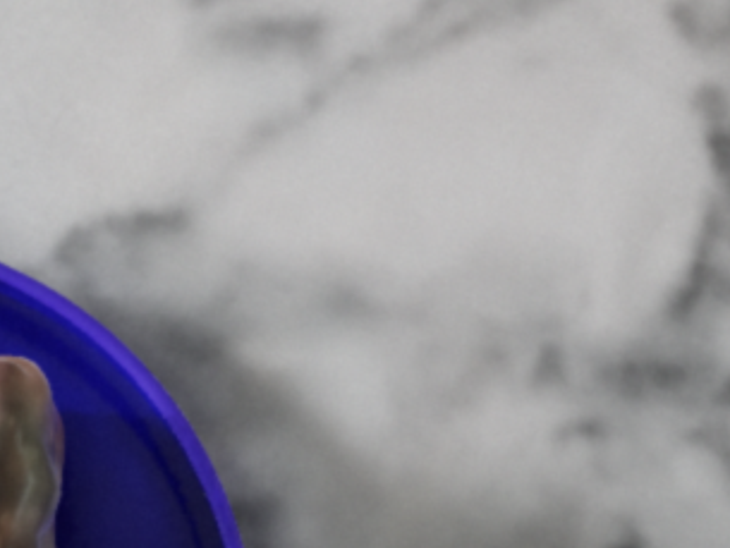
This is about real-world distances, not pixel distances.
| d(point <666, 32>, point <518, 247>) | 3.2cm |
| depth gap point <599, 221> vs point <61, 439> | 2.3cm |
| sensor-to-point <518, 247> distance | 15.3cm |
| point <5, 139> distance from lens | 15.0cm |
